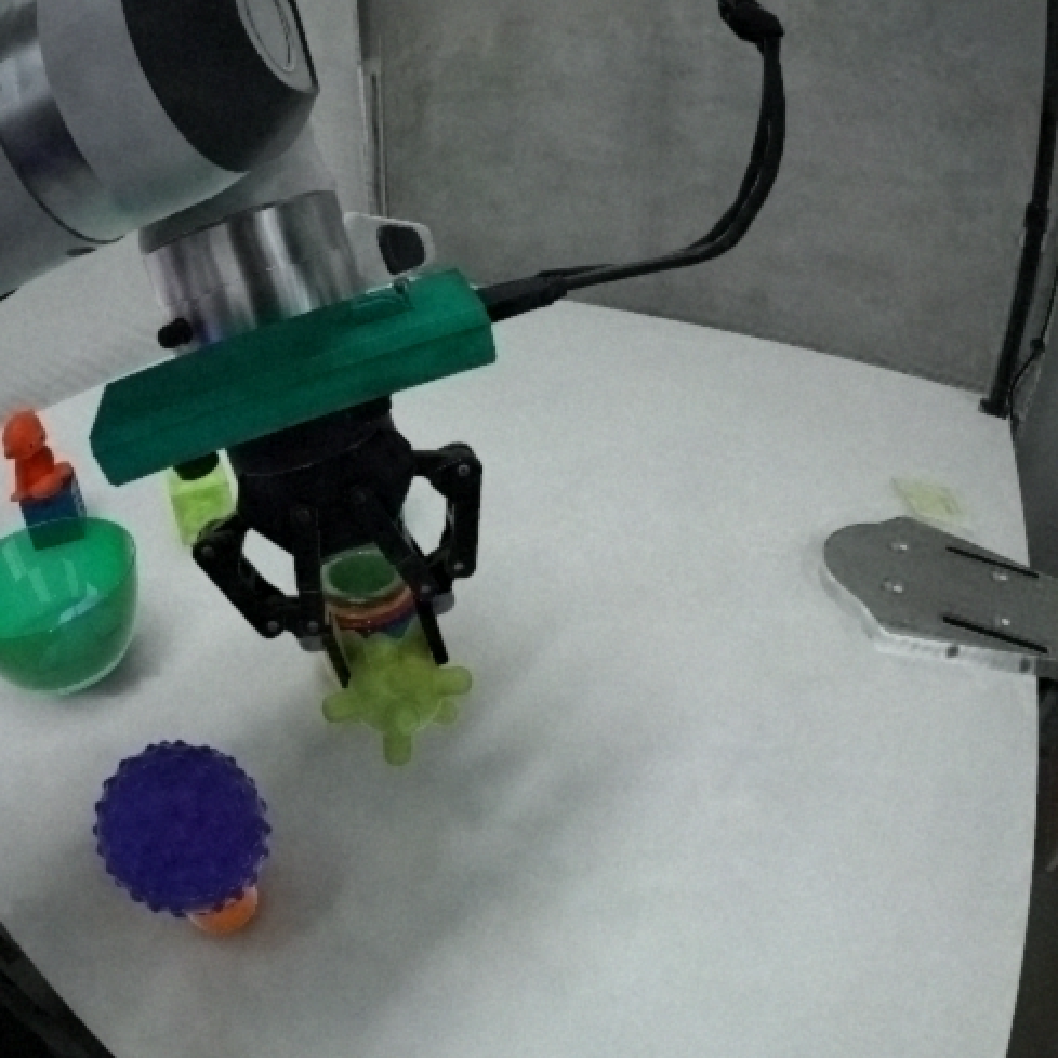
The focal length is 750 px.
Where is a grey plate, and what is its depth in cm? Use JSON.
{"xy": [953, 619], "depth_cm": 50.3}
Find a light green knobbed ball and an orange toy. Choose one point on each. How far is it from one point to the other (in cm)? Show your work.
Light green knobbed ball: at (407, 699), depth ≈ 33.9 cm
Orange toy: at (33, 457), depth ≈ 61.1 cm
Offset in the image plane ≈ 41.5 cm
Depth offset = 61.1 − 33.9 = 27.2 cm
Distance = √(offset in the image plane² + depth offset²) = √(41.5² + 27.2²) = 49.6 cm
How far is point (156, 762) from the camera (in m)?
0.293
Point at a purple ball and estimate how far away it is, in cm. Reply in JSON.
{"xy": [204, 803], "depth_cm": 28.4}
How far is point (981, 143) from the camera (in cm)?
80.8
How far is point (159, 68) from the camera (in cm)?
14.6
